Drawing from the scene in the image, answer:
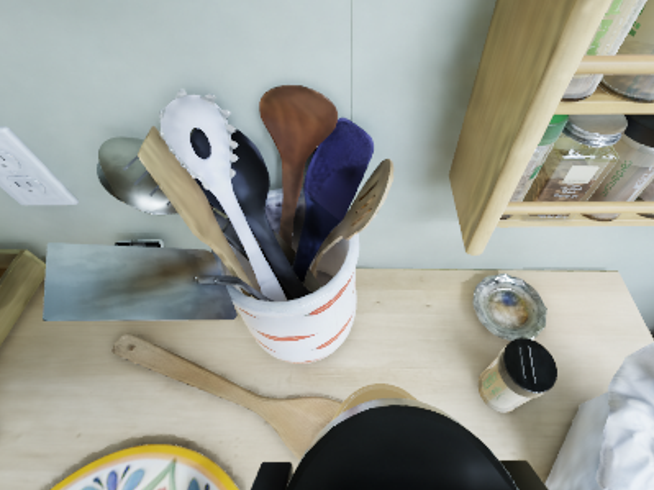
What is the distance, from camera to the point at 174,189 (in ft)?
0.935

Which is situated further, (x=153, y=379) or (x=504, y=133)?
(x=153, y=379)

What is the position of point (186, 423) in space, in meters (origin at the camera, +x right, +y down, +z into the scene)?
(-0.151, 0.190, 0.454)

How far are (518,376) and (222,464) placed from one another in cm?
31.7

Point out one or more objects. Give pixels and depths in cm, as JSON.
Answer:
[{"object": "metal turner", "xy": [69, 279], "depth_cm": 25.0}, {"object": "white tissue", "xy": [653, 441], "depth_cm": 28.2}, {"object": "small dish", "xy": [520, 317], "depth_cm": 47.3}]

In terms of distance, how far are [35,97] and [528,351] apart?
19.92 inches

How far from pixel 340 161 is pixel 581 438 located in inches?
14.30

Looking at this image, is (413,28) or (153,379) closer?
(413,28)

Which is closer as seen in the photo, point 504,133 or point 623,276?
point 504,133

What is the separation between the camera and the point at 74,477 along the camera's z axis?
0.423 metres

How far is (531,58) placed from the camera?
6.88 inches

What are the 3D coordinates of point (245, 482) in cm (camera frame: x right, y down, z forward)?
(-7.8, 23.4, 42.0)

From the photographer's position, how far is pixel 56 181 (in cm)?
41.6

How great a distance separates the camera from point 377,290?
51.5 centimetres

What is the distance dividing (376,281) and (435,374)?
0.459ft

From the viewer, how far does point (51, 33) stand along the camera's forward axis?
0.883ft

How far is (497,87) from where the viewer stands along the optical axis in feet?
0.734

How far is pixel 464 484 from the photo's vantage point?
7.5cm
